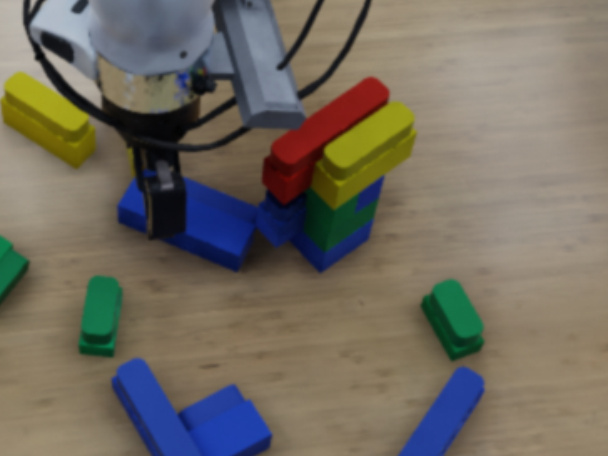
Has the short blue block @ 221,421 got more than 0.7m of space between it and the camera? True or false?
Answer:
true
Report the depth value at the green block @ 99,299. (Unit: meters) Round it. Tell me briefly.
Answer:
1.2m from the camera.
How far is the point at 537,187 from me, looking through this camera? (Unit: meters) Round it. Tell me briefly.
Answer:
Around 1.4m.
How far off is the red block @ 299,162 from whoever took this picture? (Unit: meters) Round it. Tell me briefly.
Answer:
Somewhere near 1.2m.
Please tell me the depth of the point at 386,271 as seen from the camera. (Unit: meters) Round it. Tell me briefly.
Answer:
1.3m or so.
